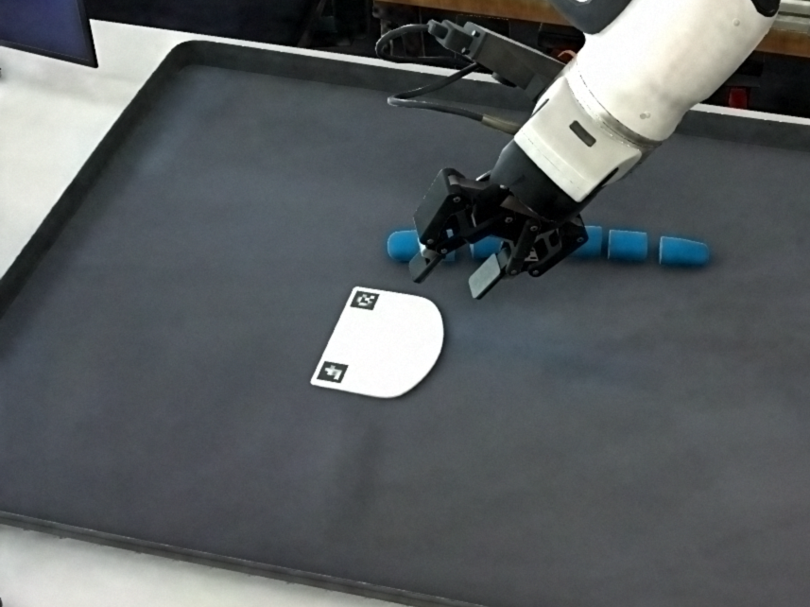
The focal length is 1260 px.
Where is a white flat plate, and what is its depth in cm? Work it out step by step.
Position in the image: (382, 338)
Edge pixels: (332, 334), (439, 355)
Size in the image = sqrt((439 - 332)^2 + (355 - 334)^2) = 109 px
Actual size ≈ 9.4 cm
Depth = focal length * actual size / size in the image = 1260 * 9.4 / 109 = 108.7 cm
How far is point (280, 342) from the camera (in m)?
1.053
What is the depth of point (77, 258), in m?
1.125
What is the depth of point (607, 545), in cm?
91.1
